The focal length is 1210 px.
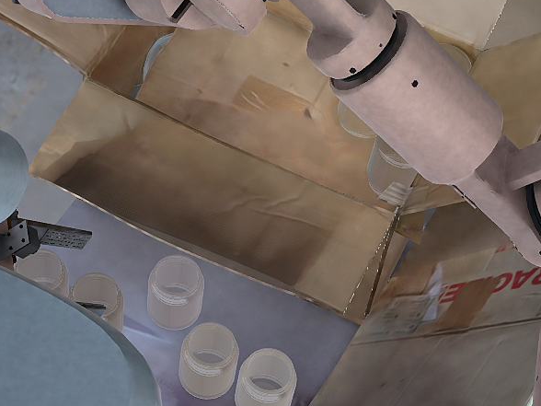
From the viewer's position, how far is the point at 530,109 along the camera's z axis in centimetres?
119.2

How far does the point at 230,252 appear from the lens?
1.145 m

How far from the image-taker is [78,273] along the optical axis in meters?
1.364

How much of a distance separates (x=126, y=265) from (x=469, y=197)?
0.678 m

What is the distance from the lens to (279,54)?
1403mm

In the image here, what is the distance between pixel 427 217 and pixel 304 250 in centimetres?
34.5

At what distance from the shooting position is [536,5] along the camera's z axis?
240.3cm

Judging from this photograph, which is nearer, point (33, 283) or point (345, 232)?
point (33, 283)

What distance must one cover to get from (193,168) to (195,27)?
497 mm

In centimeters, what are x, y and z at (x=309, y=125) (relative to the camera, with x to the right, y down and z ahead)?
(4.4, -8.6, 134.9)

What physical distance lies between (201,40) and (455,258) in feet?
1.267

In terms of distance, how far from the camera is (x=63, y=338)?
599 millimetres

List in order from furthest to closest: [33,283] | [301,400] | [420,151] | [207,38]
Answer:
1. [207,38]
2. [301,400]
3. [420,151]
4. [33,283]

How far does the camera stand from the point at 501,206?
768 millimetres

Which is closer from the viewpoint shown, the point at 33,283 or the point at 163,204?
the point at 33,283

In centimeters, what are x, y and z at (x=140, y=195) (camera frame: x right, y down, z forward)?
(-12.7, -0.7, 118.1)

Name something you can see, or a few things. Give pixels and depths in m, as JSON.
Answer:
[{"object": "open brown cardboard box", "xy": [314, 264], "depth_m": 1.147}]

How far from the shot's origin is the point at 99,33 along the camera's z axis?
1.286m
